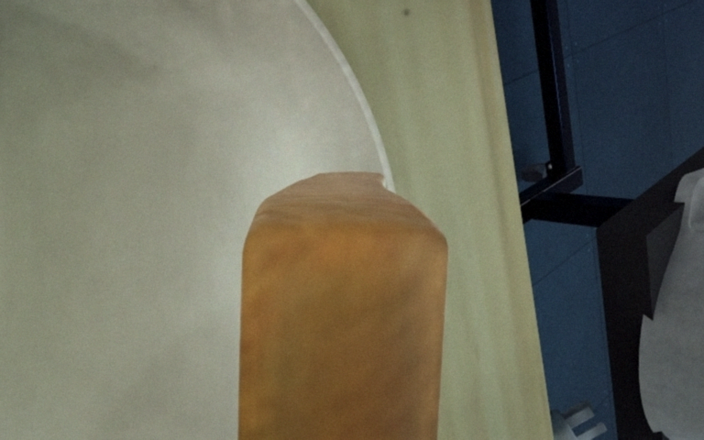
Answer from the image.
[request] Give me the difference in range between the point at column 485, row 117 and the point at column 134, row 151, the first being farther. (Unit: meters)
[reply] ~0.106 m
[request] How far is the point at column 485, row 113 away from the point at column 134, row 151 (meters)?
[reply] ~0.157 m
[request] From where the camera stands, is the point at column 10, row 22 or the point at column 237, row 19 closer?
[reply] the point at column 10, row 22
